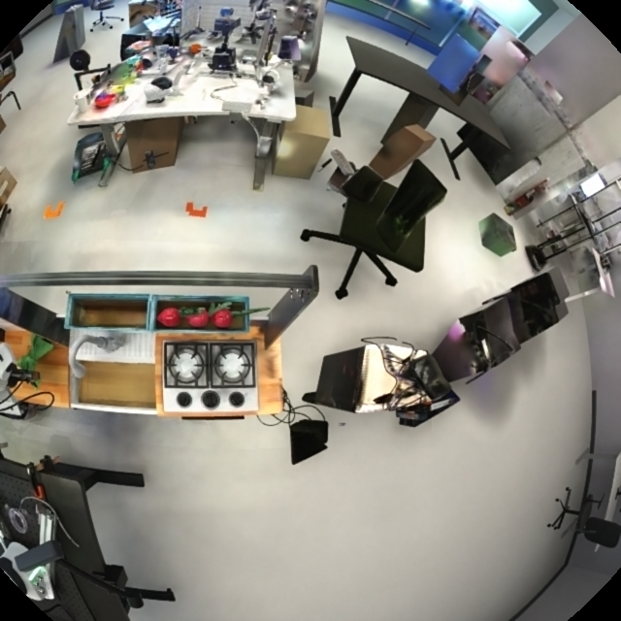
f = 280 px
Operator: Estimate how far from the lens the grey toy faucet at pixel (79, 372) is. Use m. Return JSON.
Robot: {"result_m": 0.535}
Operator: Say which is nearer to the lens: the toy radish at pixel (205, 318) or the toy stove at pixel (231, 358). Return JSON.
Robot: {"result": "toy radish"}
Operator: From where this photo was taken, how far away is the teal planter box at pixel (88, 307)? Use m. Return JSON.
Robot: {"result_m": 0.622}
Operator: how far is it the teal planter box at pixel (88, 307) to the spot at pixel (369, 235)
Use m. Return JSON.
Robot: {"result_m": 1.164}
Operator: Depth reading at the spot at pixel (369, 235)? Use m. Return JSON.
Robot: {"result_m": 1.254}
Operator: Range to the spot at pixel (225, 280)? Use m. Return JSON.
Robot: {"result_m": 0.369}
